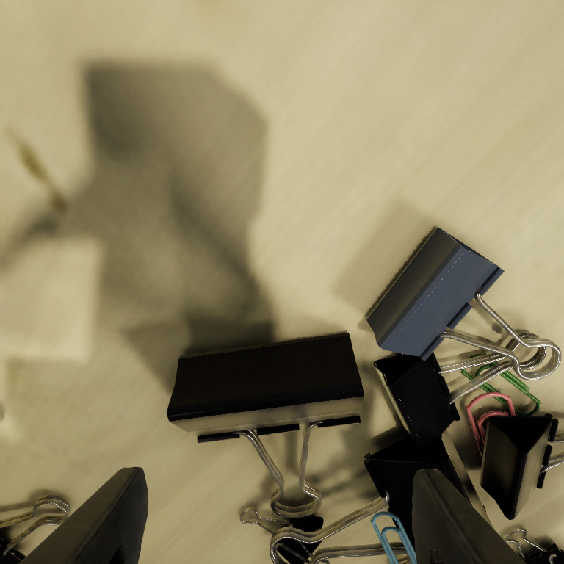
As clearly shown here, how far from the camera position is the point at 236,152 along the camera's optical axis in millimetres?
98

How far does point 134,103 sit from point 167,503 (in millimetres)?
138

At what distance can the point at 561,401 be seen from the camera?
132 mm

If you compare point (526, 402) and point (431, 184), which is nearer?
point (431, 184)

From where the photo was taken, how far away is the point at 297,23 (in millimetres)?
87

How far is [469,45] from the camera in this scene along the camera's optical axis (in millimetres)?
89

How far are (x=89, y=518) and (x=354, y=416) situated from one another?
7.6cm

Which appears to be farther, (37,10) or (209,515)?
(209,515)

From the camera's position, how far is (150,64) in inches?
3.54

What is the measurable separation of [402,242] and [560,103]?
0.155 feet

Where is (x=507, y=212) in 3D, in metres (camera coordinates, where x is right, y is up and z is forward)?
(0.059, 0.018, 0.105)

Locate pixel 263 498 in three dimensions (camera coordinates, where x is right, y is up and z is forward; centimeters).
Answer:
(-0.7, -8.1, 15.1)

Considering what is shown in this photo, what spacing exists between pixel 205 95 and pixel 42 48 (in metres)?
0.036

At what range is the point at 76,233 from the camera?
0.349 ft

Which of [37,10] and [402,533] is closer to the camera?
[37,10]

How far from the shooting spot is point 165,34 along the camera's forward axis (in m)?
0.088

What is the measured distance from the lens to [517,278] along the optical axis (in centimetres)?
11.3
